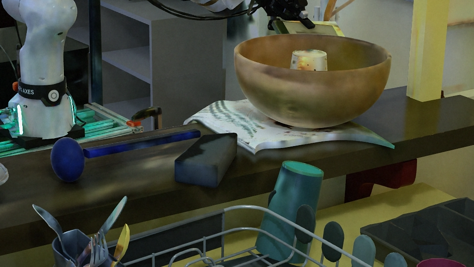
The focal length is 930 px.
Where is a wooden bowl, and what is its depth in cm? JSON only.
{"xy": [293, 90], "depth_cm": 151.6}
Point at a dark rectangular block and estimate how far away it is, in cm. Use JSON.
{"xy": [200, 169], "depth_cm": 138.1}
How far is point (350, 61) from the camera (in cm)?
173.4
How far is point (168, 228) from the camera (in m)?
1.326
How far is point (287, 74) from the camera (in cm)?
150.9
